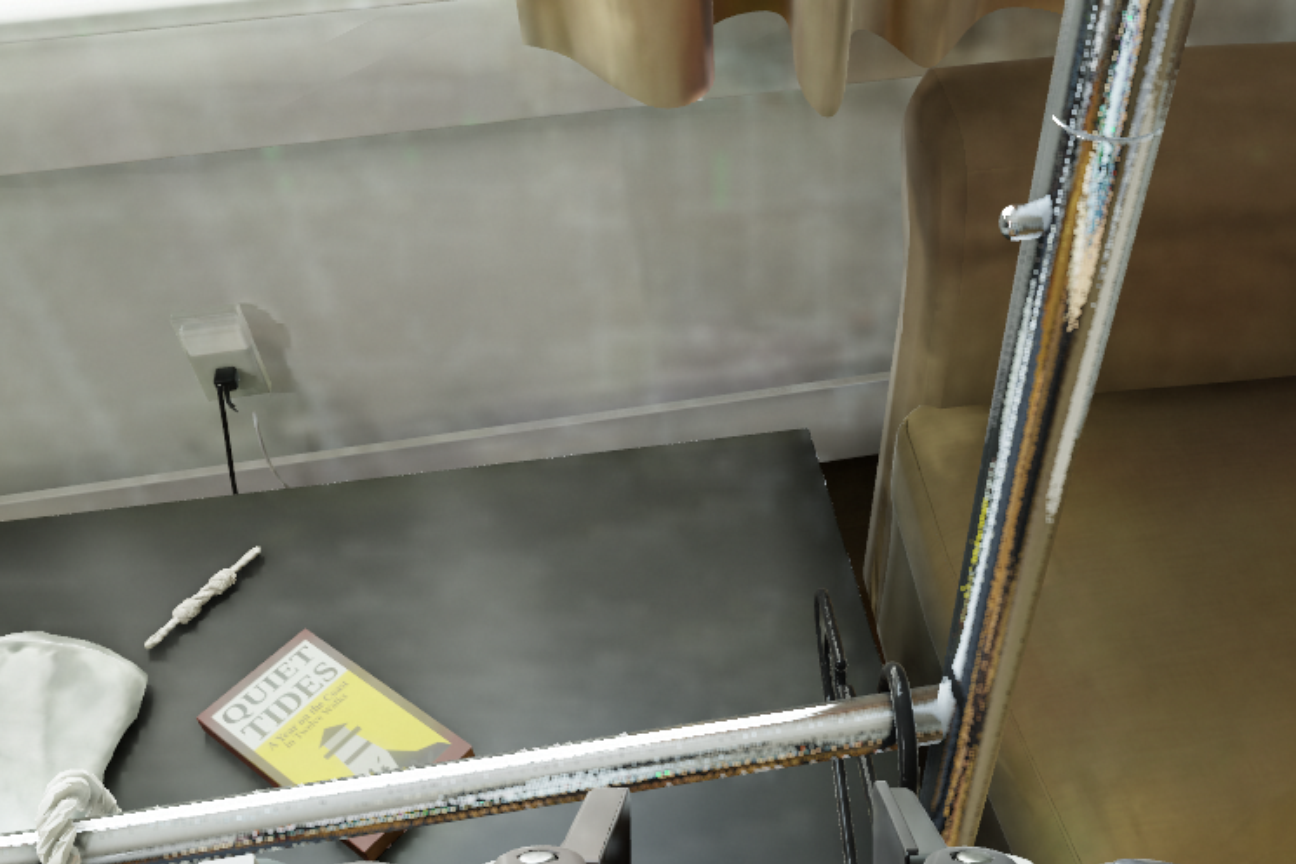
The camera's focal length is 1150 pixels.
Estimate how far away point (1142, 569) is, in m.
0.988
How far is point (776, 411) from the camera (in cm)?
162.6
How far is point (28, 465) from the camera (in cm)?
146.8
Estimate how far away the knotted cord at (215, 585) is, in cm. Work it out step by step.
True size ≈ 12.1 cm
Endpoints: (145, 646), (260, 547)
Apparent size = √((260 - 145)² + (646 - 547)²) = 152 px
Distance from the camera = focal length · true size / apparent size = 1150 · 12.1 / 152 = 91.5 cm
